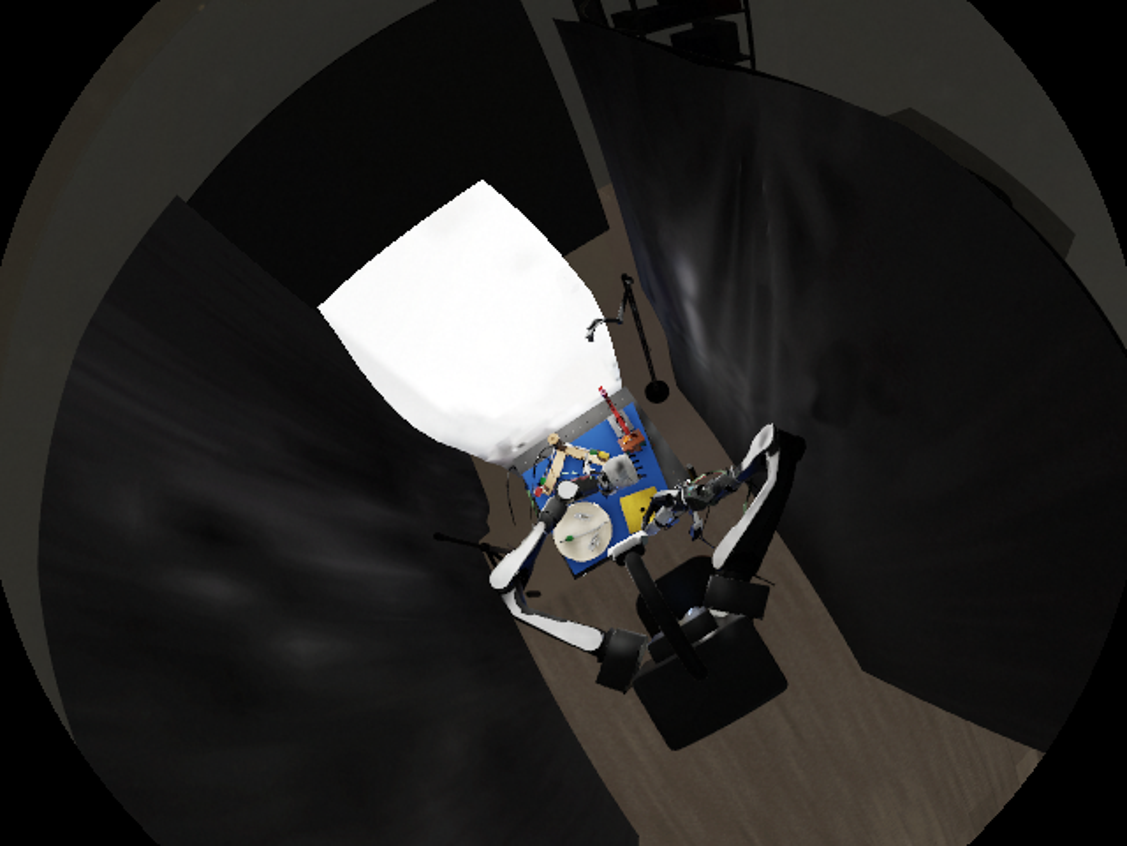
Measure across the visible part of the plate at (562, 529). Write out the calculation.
Physical size ~ 19.7 cm
Edges: (568, 556), (600, 506)
Size in the image = sqrt((600 - 568)**2 + (556 - 506)**2) = 59 px
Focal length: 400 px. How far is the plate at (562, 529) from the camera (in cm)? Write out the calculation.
Depth = focal length * physical size / size in the image = 400 * 19.7 / 59 = 133.6 cm
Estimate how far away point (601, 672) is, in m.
0.74
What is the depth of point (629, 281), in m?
1.12
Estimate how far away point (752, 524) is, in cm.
73.2
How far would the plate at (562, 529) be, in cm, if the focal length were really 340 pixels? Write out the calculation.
Depth = focal length * physical size / size in the image = 340 * 19.7 / 59 = 113.5 cm
